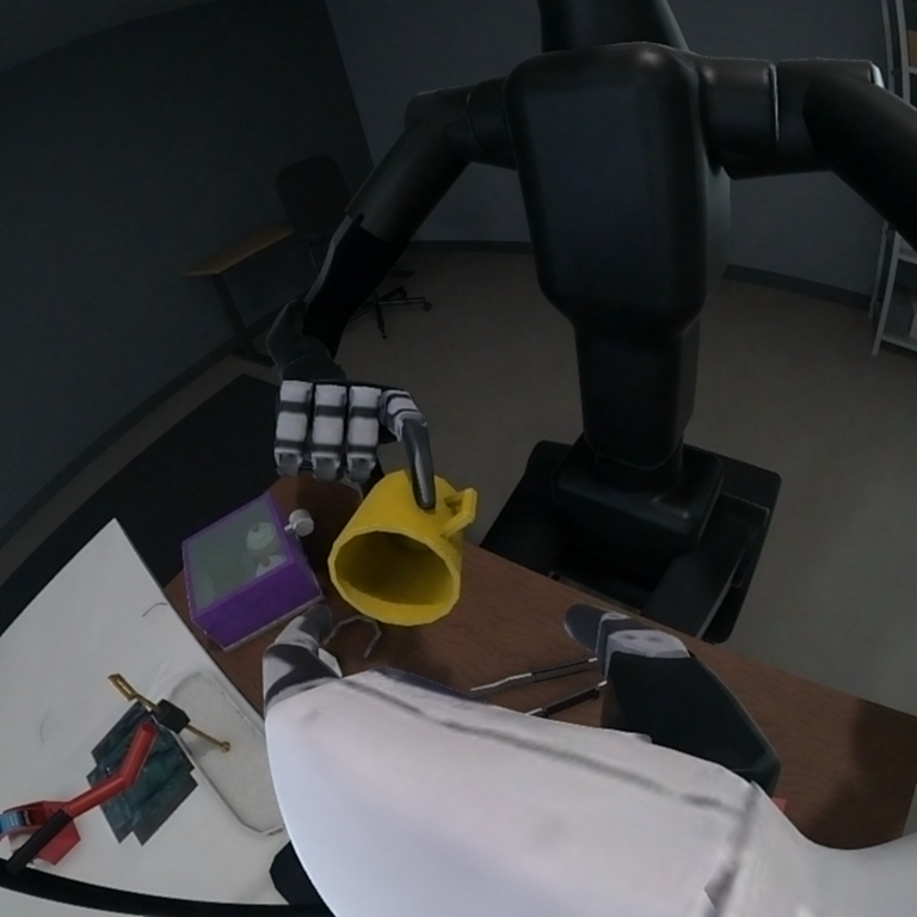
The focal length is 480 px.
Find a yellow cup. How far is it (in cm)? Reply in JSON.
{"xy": [400, 553], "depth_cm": 26.4}
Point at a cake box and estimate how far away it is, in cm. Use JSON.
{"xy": [238, 589], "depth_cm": 42.8}
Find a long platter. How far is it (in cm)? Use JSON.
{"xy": [205, 711], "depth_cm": 39.6}
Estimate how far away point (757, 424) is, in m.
1.526
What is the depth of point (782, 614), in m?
1.006
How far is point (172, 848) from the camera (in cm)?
28.4
